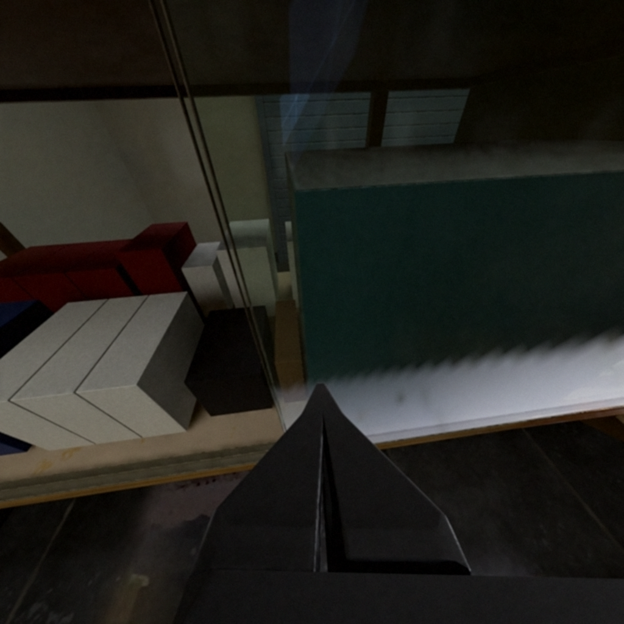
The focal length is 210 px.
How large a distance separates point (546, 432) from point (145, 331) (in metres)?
1.550

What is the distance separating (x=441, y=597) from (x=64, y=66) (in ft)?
1.614

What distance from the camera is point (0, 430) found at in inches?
9.94

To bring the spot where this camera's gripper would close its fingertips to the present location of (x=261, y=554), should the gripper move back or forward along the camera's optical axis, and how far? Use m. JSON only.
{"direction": "back", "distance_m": 0.080}

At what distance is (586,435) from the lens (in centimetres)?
95.2

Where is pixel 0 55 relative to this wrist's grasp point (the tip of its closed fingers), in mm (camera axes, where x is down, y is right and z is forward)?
(-292, -307, 94)

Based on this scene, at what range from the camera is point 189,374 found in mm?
273

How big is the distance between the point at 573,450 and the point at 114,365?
1.597 metres

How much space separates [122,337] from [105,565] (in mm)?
1015

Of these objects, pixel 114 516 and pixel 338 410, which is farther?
pixel 114 516

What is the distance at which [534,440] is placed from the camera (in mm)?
944

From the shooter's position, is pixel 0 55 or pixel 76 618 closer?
pixel 0 55

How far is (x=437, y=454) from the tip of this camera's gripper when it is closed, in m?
1.121

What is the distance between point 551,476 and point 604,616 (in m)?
1.375

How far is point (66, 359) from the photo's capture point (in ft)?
0.842

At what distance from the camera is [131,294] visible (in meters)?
0.425

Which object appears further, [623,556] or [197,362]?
[623,556]

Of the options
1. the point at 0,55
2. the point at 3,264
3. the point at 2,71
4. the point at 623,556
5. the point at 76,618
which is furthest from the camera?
the point at 623,556

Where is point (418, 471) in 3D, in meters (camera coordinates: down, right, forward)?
(0.656, 0.438, 0.872)

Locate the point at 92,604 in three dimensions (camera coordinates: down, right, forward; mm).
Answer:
(895, -672, 650)

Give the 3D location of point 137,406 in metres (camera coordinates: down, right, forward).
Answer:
(0.113, -0.209, 0.255)

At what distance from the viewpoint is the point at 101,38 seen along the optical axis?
0.178m

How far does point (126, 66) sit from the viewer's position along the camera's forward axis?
0.257 metres

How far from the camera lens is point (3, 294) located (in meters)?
0.394

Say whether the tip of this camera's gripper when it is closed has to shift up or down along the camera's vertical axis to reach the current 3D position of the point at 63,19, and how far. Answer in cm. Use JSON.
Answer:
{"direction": "up", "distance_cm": 24.6}

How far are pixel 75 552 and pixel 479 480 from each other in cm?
149.4

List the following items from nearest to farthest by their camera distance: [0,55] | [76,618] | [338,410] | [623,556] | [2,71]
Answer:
[338,410] < [0,55] < [2,71] < [76,618] < [623,556]
